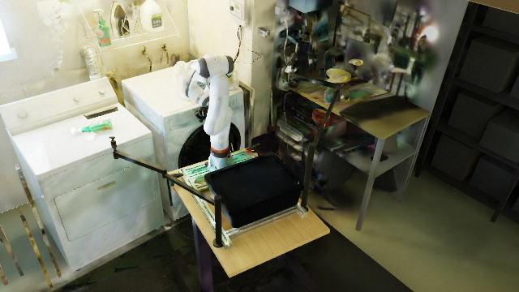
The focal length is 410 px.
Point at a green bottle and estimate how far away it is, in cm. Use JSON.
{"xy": [103, 41], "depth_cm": 295.0}
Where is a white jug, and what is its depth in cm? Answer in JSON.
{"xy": [150, 17], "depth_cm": 315.2}
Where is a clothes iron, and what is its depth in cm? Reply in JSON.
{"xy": [117, 19], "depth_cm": 304.1}
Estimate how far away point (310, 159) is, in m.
2.117
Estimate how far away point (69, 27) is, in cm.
300.0
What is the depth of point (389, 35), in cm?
313.8
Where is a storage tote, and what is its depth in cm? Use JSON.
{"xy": [245, 191], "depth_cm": 220.9}
